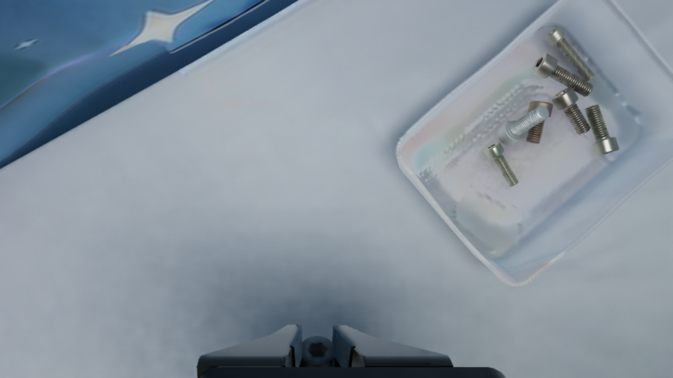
Question: If the gripper moves 280 mm in the direction it points, is it still short of the short bolt at (577, 121), or not?
Answer: No

Question: Tell me the sideways distance I'd have to cover to line up with the small bolt at (512, 181). I need it in mm. Reply in plain English.
Answer: Probably 118 mm right.

Question: Looking at this frame, should the TCP go left to align with the bolt at (545, 68)?
Answer: No

Question: The short bolt at (577, 121) sits on which side of the fingers, left or right? Reply in plain English.
Answer: I'm going with right.

Question: Q: lateral offset of the silver bolt at (596, 118) from the end effector's fingertips. I need it in mm. Reply in plain English.
Answer: Around 165 mm right.

Question: Vertical misalignment, gripper frame, to the small bolt at (512, 181): how much and which way? I need it in mm. Reply in plain English.
Answer: 24 mm up relative to the gripper axis.

Question: how far forward must the claw go to be level with the small bolt at (512, 181)
I need it in mm. Reply in plain English.
Answer: Close to 150 mm.

